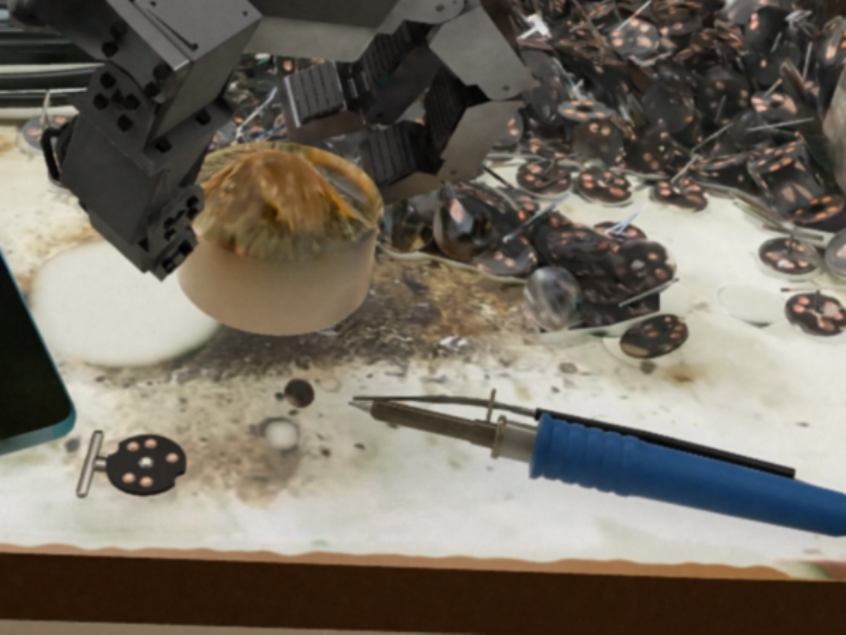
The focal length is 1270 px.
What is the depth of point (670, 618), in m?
0.409
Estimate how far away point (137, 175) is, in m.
0.329
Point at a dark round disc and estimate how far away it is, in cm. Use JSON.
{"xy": [791, 249], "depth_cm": 54.2}
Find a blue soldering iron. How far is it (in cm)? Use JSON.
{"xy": [657, 466], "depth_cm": 41.0}
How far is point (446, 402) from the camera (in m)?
0.427
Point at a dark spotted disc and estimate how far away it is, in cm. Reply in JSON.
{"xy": [540, 182], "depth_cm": 56.7}
